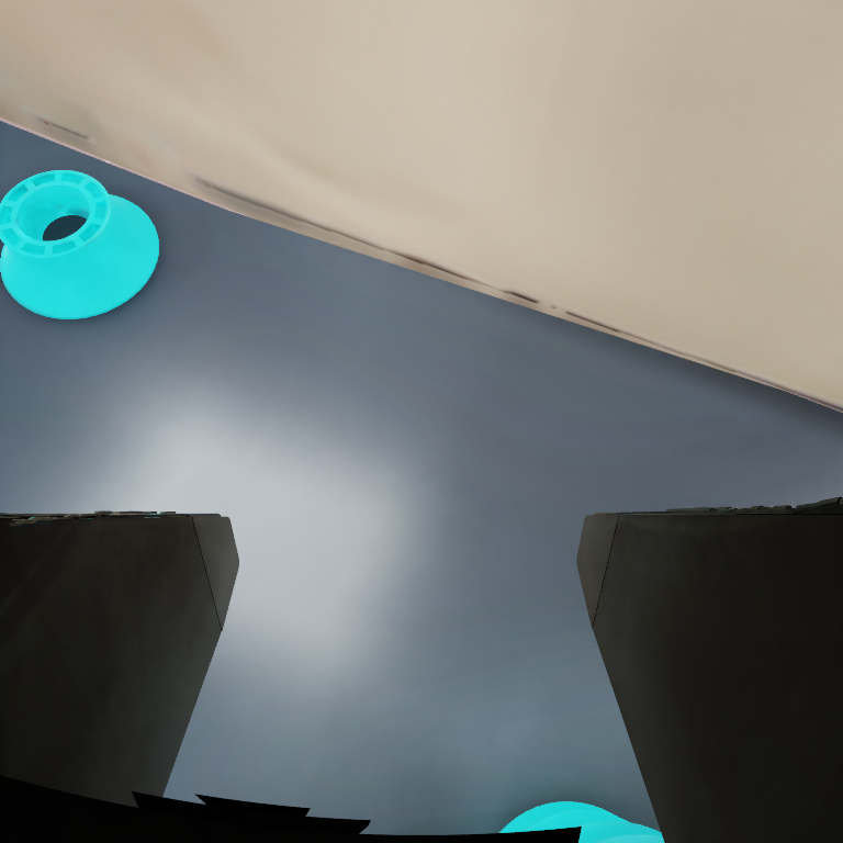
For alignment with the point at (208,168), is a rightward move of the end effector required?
nope
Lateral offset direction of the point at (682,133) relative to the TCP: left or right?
Right, I think.
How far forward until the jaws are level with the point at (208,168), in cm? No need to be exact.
Roughly 22 cm ahead of the tips.
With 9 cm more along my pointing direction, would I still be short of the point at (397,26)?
yep
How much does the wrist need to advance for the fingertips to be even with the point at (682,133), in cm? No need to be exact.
12 cm or so.
